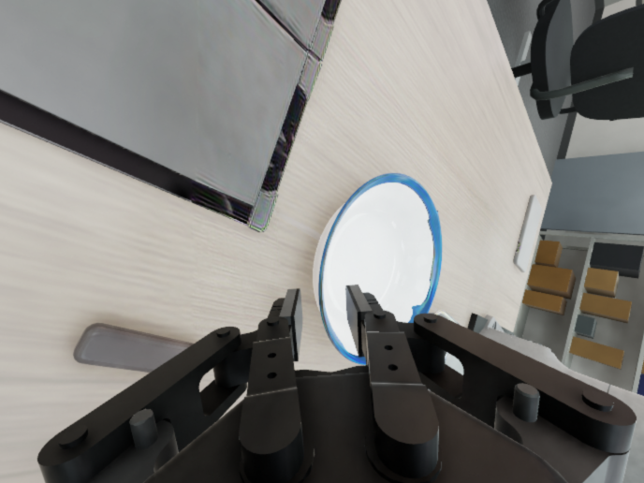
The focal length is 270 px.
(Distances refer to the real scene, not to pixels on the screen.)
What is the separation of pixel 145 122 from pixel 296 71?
9.4 cm

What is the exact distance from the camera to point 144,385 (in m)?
0.08

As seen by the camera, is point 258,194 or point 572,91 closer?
point 258,194

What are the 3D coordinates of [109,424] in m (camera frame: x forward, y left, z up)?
(0.063, 0.051, -0.044)

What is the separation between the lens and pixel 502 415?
0.07 meters

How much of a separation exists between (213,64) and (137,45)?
33 mm

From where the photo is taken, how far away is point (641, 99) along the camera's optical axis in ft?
3.83

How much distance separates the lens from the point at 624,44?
3.514 feet

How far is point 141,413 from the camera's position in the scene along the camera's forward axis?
0.217 ft

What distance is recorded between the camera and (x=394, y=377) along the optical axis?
67 millimetres

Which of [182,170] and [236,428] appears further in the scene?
[182,170]

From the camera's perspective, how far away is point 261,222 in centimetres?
16.9

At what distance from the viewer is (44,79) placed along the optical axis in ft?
0.34

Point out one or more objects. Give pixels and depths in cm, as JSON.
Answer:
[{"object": "grey rectangular slab", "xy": [531, 212], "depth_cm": 50.2}]

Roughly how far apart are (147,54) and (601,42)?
1.69 metres

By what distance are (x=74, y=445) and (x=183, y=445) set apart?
3.0cm

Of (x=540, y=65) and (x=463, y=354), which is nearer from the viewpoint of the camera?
(x=463, y=354)

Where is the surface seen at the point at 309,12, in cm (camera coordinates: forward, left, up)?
(17.2, 0.8, 14.2)
